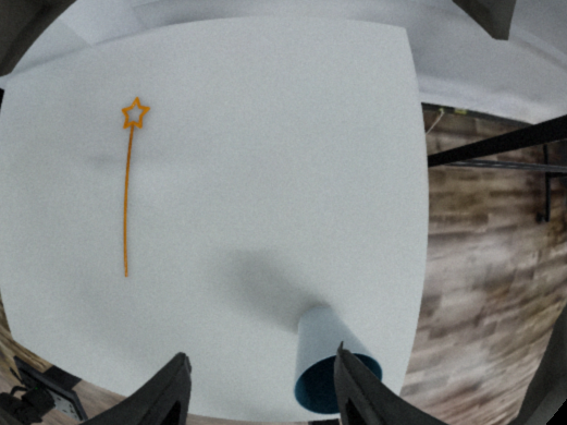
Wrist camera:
[request] Up or down, in the image from the gripper's camera, to point the fingers at the orange stick?
[reply] up
[request] Is it a move to the right to line the TCP up with the orange stick?
[reply] no
[request] Is the gripper going to be short of the orange stick even after moving 60 centimeters in the direction it points?
[reply] no
[request] Follow the gripper's pointing line: does it get within 5 centimeters of the surface at (x=322, y=351)?
[reply] no
[request] tcp to the surface at (x=322, y=351) along the approach axis, how far
[reply] approximately 7.4 centimeters
[request] Is the surface at (x=310, y=335) less than 20 centimeters from where the fingers end?
[reply] yes
[request] left shift needed to align gripper with the surface at (x=319, y=329)?
[reply] no
[request] Would a 8.6 centimeters advance of the TCP along its approach vector fall short of the surface at (x=319, y=329)?
[reply] yes
